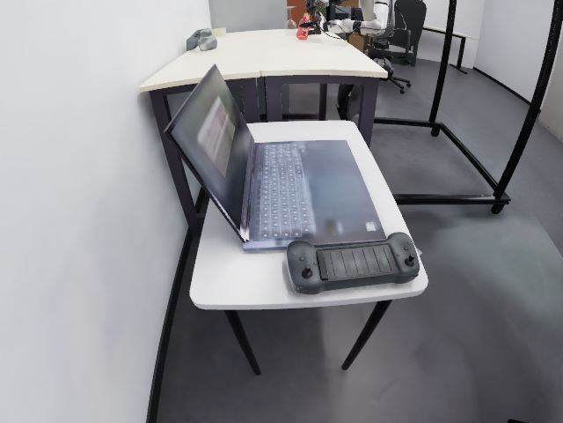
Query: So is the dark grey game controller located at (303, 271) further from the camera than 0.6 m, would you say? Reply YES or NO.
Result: NO.
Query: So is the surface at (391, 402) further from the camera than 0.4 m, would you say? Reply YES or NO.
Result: YES.
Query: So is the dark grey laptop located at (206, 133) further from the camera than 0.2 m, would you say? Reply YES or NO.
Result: YES.
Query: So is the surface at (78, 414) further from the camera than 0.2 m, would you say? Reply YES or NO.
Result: YES.
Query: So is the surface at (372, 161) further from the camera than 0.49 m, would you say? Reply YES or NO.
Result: YES.
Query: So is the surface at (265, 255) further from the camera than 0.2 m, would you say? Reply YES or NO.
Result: YES.
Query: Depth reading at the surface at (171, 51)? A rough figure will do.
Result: 1.04 m.
